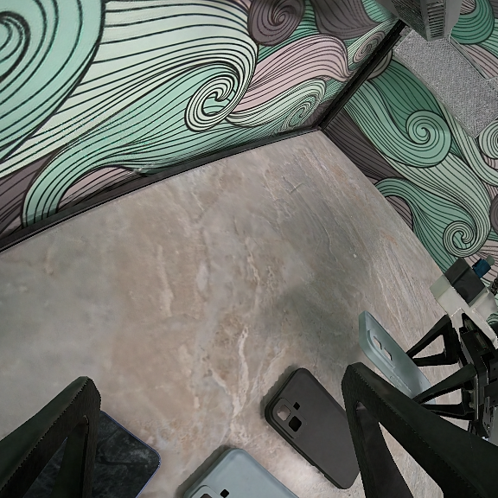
The left/right displacement of the light blue phone case at (410,373) relative to the tool tip is 204 millimeters to the right.
To land the fingertips on the black phone case at (341,468), translate the gripper 129 millimeters to the right, 230 millimeters down and 38 millimeters forward.
Of the point at (483,392) and the point at (252,423), the fingers are closer to the point at (252,423).
